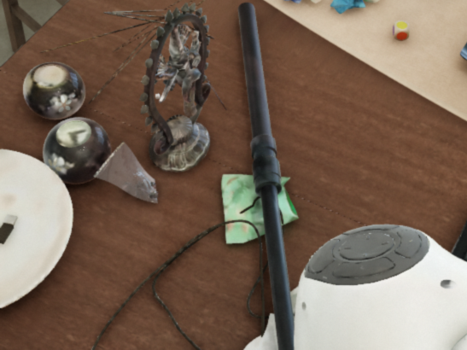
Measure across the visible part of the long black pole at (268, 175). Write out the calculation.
Actual span ~ 3.1 cm
Opposite edges: (253, 178), (280, 174)
Apparent span = sqrt((280 - 253)**2 + (178 - 174)**2) = 27 px
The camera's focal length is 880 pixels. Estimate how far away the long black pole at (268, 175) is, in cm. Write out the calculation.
Depth = focal length * actual span / apparent span = 880 * 3.1 / 27 = 101.0 cm
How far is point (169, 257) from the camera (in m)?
0.99
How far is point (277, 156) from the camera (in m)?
1.09
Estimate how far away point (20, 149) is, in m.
1.09
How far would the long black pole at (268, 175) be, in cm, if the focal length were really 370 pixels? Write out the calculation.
Depth = focal length * actual span / apparent span = 370 * 3.1 / 27 = 42.5 cm
